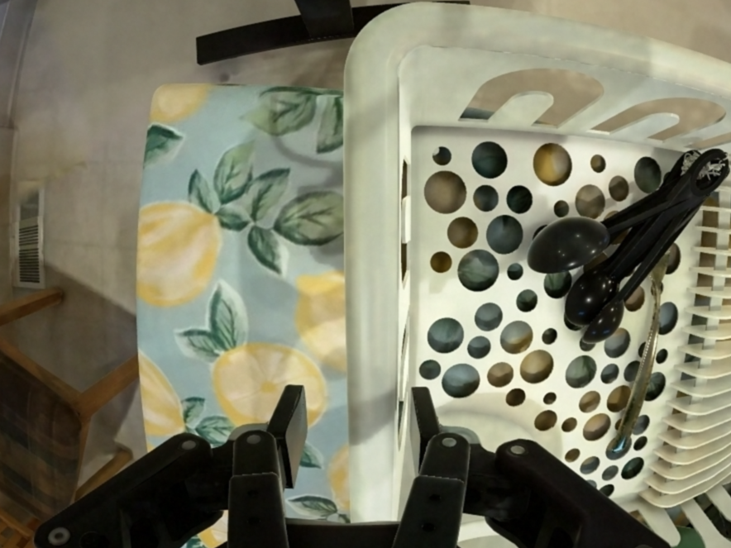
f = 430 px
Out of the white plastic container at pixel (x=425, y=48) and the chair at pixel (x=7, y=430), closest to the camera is the white plastic container.
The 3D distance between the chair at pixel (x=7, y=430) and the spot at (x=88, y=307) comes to forty-eight centimetres.
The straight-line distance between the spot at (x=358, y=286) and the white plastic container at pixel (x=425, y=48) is nine centimetres.
